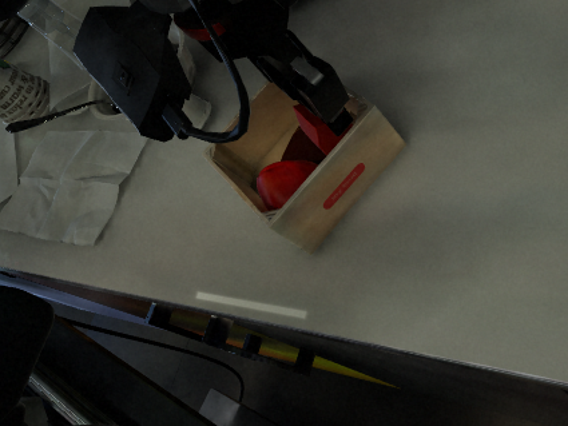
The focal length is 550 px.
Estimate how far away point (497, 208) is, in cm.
42.9
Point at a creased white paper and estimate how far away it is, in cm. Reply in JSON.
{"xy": [88, 172], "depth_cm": 70.2}
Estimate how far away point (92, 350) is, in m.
0.705
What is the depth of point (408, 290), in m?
0.434
